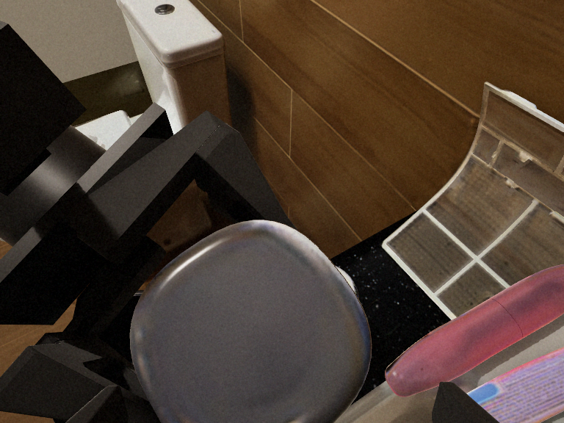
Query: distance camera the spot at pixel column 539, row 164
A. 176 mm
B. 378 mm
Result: B.
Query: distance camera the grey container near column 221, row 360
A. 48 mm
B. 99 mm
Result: B.
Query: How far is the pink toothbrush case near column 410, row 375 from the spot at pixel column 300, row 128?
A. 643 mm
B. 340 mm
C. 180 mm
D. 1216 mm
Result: A.
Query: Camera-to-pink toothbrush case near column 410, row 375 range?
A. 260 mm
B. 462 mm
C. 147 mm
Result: A.
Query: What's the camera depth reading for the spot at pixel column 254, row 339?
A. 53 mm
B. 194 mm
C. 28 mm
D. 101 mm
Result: D.
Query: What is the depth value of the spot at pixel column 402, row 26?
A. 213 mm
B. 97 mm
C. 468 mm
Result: C.
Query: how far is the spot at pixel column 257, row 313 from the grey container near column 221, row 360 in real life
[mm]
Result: 15 mm
